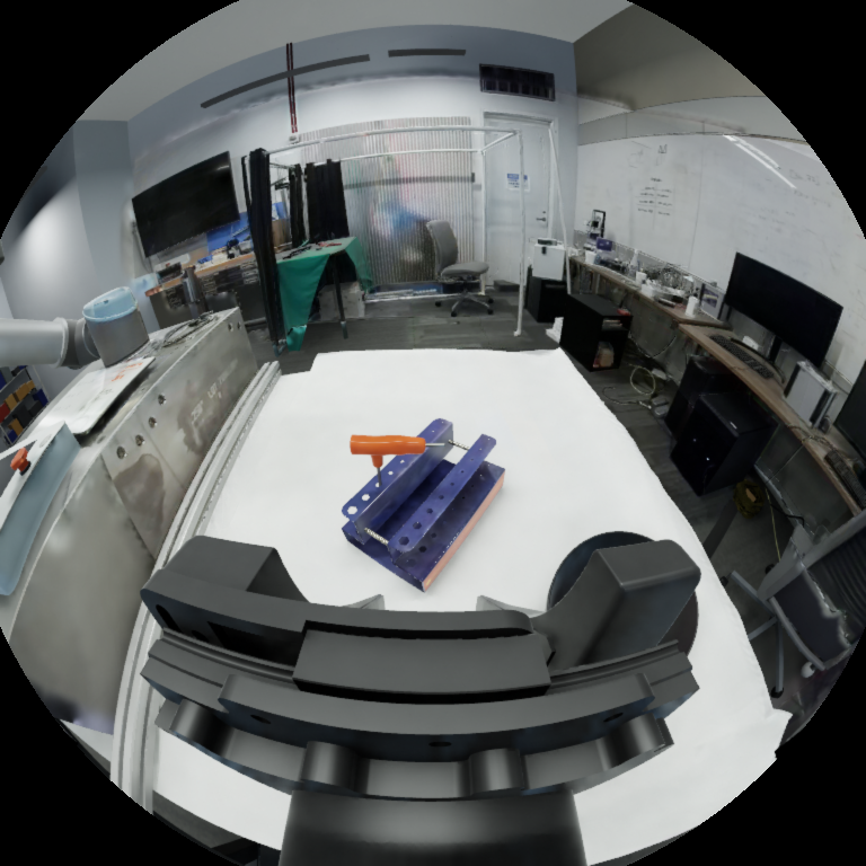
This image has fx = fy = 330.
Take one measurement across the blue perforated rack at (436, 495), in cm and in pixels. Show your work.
Physical span ≈ 13.0 cm
Edges: (387, 464), (472, 528)
Apparent span = √((472 - 387)² + (528 - 464)²) = 106 px
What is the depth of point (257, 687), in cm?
2.4
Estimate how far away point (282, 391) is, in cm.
67.5
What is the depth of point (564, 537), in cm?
37.6
